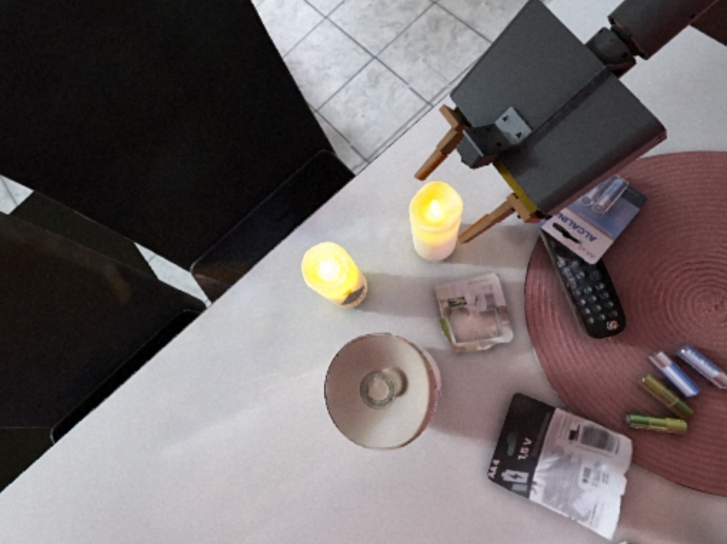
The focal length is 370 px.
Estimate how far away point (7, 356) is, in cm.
75.7
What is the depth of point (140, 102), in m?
0.649
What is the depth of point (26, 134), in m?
0.583
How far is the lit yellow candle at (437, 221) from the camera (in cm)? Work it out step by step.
Real size ≈ 4.7 cm
Endpoints: (411, 221), (459, 221)
Size in the image = 459 − 411 = 48 px
Depth = focal length × real size ÷ size in the image = 370 × 4.7 ÷ 48 = 36.2 cm
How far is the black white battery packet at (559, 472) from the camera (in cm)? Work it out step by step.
Real size ≈ 9.7 cm
Endpoints: (546, 506), (583, 418)
Size in the image = √((583 − 546)² + (506 − 418)²) = 95 px
Depth = focal length × real size ÷ size in the image = 370 × 9.7 ÷ 95 = 37.8 cm
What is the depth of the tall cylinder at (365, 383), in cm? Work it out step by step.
Real size ≈ 7.8 cm
Endpoints: (328, 365), (432, 417)
Size in the image = √((432 − 328)² + (417 − 365)²) = 116 px
Depth = focal length × real size ÷ size in the image = 370 × 7.8 ÷ 116 = 24.9 cm
